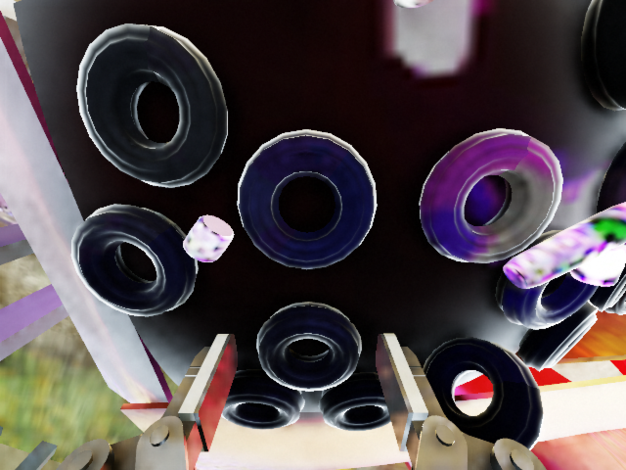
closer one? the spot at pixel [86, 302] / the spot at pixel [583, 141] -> the spot at pixel [583, 141]
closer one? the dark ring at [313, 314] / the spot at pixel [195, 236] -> the spot at pixel [195, 236]
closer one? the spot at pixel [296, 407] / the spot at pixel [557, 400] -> the spot at pixel [296, 407]
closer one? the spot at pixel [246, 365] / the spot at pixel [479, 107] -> the spot at pixel [479, 107]
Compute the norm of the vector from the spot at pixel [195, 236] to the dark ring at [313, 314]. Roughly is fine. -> 6 cm
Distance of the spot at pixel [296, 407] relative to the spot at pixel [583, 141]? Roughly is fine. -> 18 cm
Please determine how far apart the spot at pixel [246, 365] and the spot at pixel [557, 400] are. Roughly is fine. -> 25 cm
